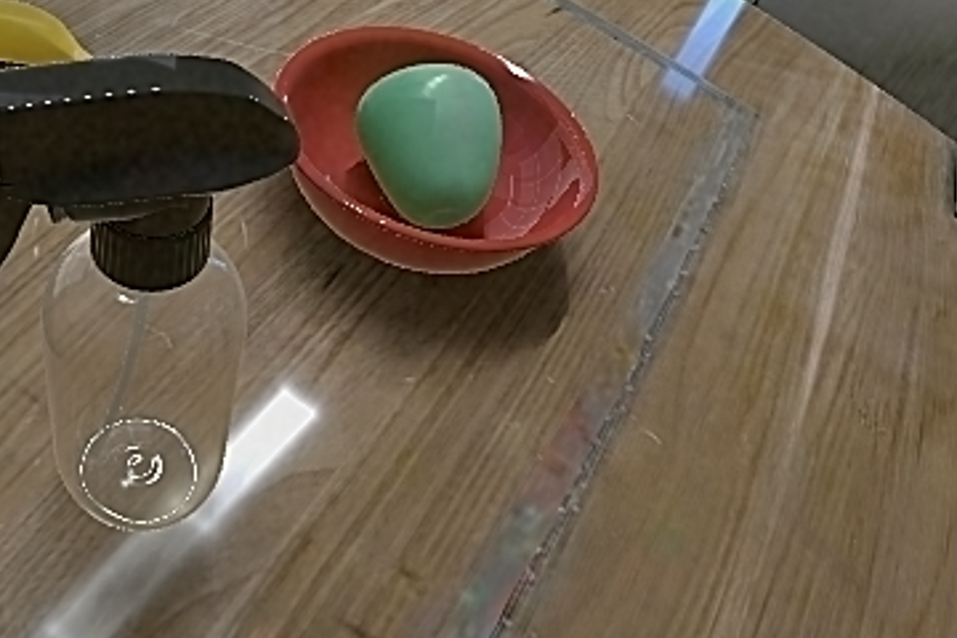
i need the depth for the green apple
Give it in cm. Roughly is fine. 39 centimetres
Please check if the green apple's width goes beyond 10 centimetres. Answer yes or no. no
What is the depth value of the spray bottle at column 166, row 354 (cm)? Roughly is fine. 22 centimetres
